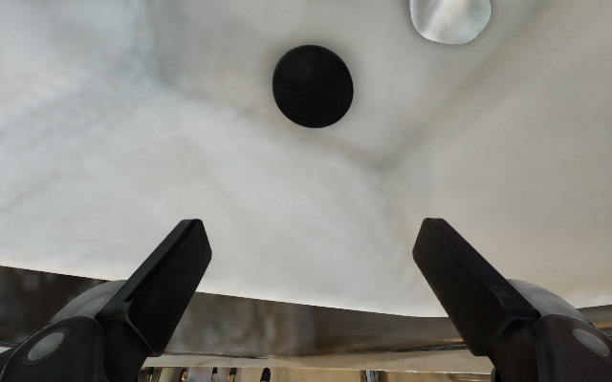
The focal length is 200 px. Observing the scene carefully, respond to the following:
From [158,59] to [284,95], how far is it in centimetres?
11.7

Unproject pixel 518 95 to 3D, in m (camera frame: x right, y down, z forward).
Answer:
(0.167, -0.075, 0.158)

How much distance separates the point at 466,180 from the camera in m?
0.182

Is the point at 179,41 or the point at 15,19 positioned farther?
the point at 179,41

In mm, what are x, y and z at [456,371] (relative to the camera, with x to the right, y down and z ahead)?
(137, 165, 183)

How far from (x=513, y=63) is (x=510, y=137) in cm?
6.2

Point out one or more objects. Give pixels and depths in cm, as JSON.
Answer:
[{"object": "sink stopper", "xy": [319, 74], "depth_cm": 16.6}]

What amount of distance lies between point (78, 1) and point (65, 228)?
0.133 meters

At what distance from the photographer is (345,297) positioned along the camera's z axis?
15.6 centimetres

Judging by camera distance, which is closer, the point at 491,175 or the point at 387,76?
the point at 491,175

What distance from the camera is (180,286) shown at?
0.211 feet

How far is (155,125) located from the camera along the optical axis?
162 millimetres

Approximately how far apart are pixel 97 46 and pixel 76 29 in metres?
0.015

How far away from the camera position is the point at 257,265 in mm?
142

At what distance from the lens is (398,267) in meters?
0.190

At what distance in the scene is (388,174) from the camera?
25.4 centimetres

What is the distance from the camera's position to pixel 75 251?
0.345 ft
